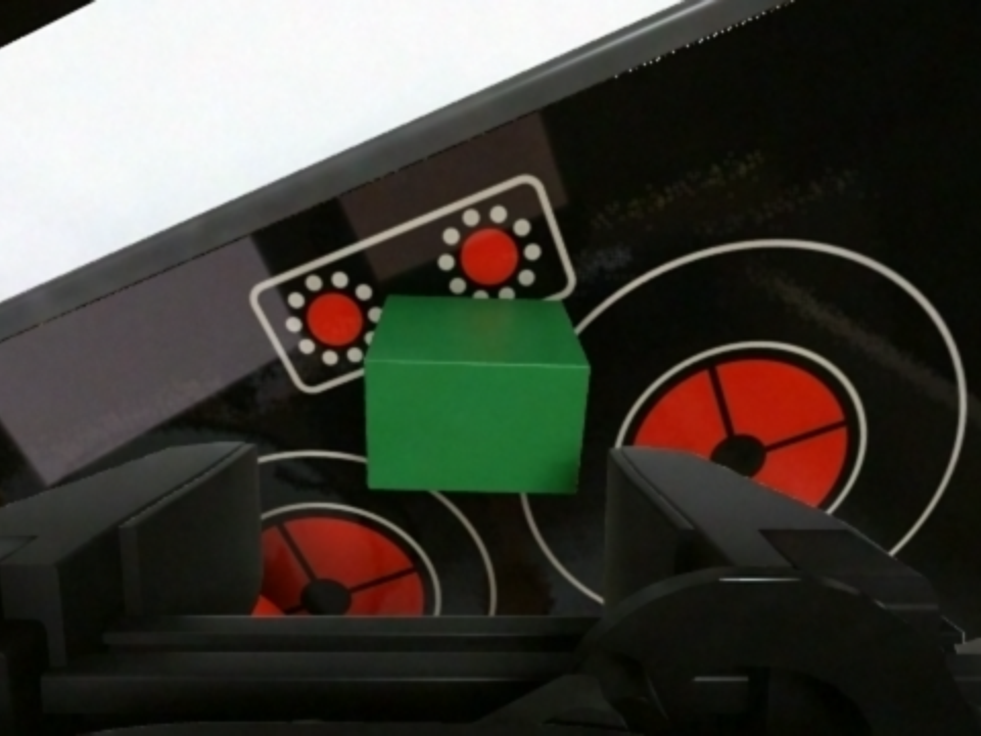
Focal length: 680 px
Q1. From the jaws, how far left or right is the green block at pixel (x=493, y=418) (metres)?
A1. For the green block at pixel (x=493, y=418): 0.010m right.

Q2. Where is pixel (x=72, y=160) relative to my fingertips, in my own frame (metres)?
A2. To get to pixel (x=72, y=160): 0.077m left, 0.058m up and 0.048m forward.

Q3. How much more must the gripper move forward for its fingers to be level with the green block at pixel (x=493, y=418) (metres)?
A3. 0.019m.

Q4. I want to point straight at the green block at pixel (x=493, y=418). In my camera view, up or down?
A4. Needs to go up.

